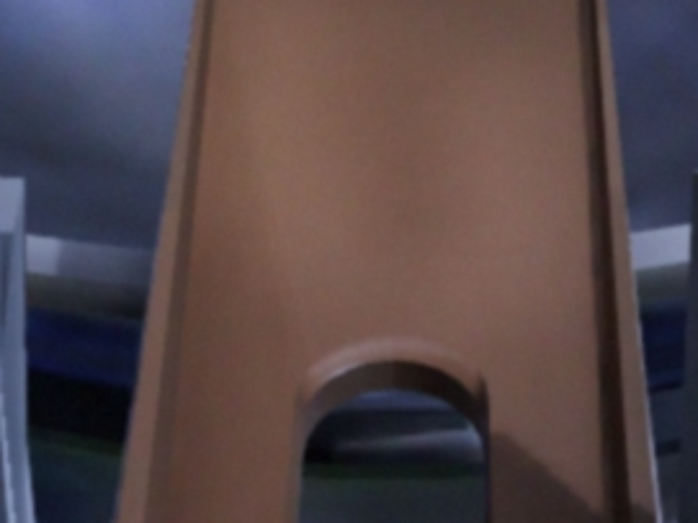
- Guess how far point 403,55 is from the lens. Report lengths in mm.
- 119 millimetres
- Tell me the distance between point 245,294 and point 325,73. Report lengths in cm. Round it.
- 2 centimetres
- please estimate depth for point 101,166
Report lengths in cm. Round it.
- 26 centimetres
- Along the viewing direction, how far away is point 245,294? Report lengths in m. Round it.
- 0.10 metres
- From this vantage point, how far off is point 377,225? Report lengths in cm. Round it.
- 11 centimetres
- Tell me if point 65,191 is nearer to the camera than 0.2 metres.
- Nope
